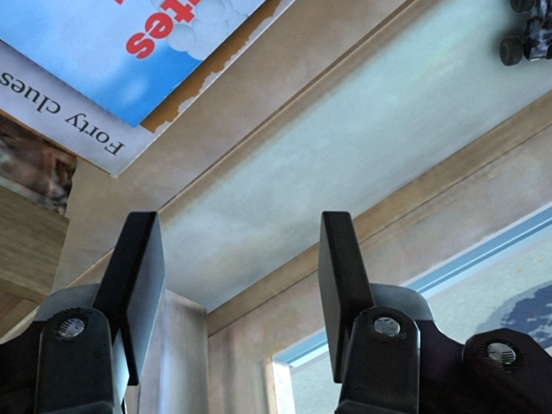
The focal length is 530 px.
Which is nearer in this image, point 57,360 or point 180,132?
point 57,360

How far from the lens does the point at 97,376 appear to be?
85mm

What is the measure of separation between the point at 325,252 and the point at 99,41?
0.171m

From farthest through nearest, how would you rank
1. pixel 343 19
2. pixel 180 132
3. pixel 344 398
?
pixel 180 132 > pixel 343 19 > pixel 344 398

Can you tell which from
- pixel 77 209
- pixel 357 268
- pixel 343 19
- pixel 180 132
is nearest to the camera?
pixel 357 268

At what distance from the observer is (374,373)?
0.087 m

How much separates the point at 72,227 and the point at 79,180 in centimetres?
4.9

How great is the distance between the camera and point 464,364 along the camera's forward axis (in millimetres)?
93

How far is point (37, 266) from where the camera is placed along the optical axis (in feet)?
0.869

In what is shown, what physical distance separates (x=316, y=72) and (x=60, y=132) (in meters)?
0.159

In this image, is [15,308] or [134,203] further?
[134,203]

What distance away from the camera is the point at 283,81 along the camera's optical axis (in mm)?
341

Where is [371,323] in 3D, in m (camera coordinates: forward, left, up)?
(0.097, -0.017, -0.021)

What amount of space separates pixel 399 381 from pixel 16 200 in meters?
0.248

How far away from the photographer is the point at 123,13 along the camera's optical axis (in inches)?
9.25

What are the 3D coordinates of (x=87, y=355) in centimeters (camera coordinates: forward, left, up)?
(8.9, 3.2, -2.5)

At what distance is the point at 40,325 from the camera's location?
0.336 ft

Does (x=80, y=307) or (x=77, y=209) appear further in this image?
(x=77, y=209)

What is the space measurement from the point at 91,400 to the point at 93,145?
0.774 feet

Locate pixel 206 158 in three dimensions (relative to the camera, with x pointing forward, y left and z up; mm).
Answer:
(378, 50, 34)

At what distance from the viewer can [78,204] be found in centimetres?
39.4

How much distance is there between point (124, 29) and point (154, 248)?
148 mm

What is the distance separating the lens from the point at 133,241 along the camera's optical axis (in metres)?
0.121
